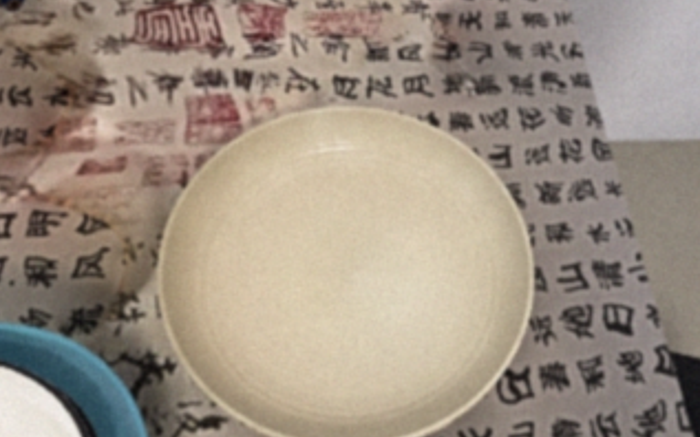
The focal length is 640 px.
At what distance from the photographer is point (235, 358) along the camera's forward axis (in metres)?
0.335

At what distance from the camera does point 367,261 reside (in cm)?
36.5

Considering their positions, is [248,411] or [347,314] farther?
[347,314]

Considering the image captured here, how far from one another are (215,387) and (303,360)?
0.047 metres

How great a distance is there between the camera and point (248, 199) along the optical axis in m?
0.379

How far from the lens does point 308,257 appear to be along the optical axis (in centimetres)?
36.5

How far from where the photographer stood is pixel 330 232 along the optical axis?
372 mm

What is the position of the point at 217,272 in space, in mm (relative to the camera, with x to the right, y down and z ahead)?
(-69, 29, 358)

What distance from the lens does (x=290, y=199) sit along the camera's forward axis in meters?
0.382

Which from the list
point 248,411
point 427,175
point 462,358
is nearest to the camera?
point 248,411

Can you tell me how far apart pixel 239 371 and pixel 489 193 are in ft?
0.553

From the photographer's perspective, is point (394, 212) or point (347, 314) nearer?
point (347, 314)

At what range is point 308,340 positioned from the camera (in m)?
0.343

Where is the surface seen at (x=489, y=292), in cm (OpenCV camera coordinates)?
(8.0, 4.2, 35.3)

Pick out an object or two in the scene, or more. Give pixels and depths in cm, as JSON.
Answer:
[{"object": "beige plate", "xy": [383, 268], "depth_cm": 36.3}]

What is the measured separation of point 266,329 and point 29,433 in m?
0.110

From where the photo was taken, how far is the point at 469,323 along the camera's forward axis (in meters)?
0.347

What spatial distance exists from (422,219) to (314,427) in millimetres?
133
